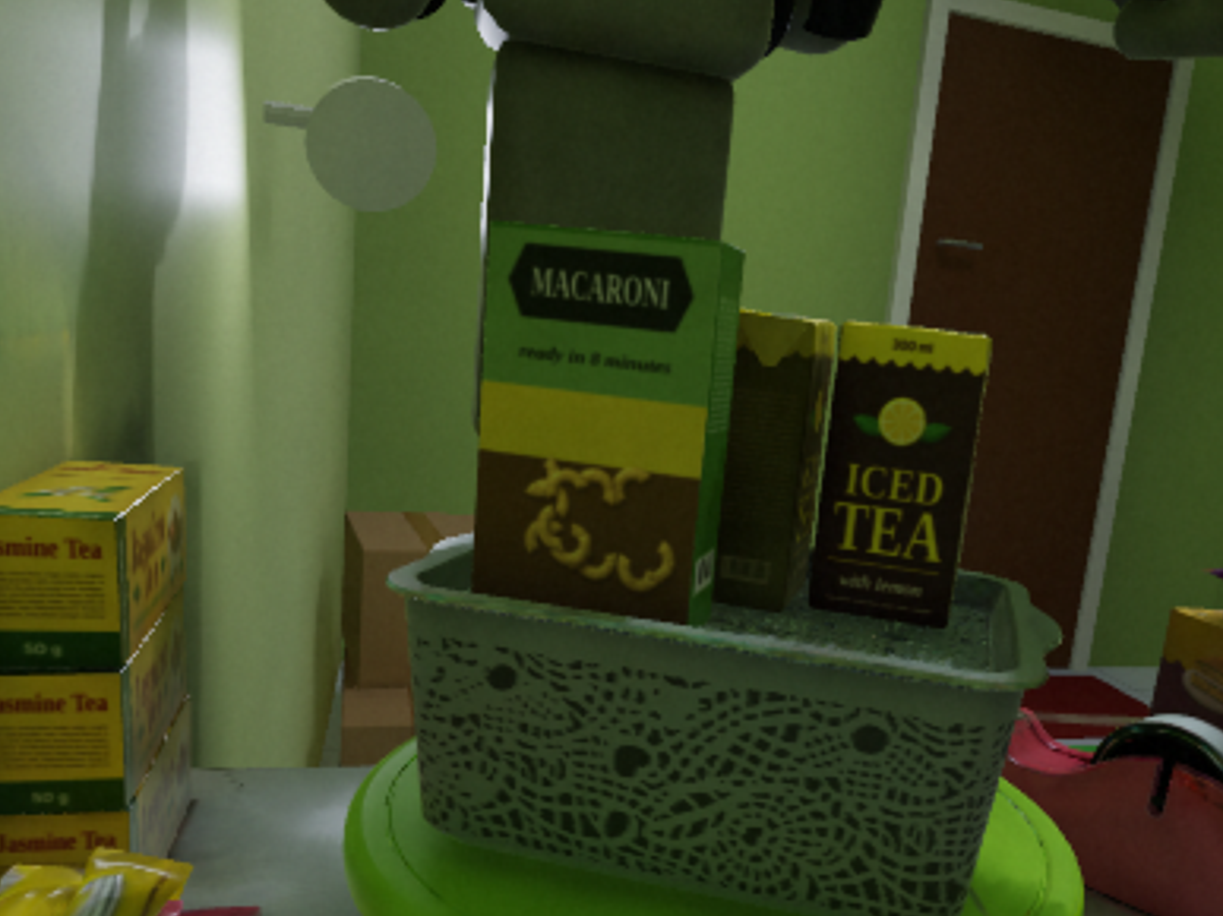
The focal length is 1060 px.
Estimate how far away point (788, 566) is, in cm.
45.2
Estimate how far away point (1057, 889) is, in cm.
43.0
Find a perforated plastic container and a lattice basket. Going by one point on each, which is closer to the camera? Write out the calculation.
Perforated plastic container: pixel (1019, 620), depth ≈ 43.1 cm
Lattice basket: pixel (576, 728), depth ≈ 38.2 cm
Depths: 38.2 < 43.1
Answer: lattice basket
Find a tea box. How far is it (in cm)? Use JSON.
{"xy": [102, 737], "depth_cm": 42.2}
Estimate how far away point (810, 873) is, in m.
0.376
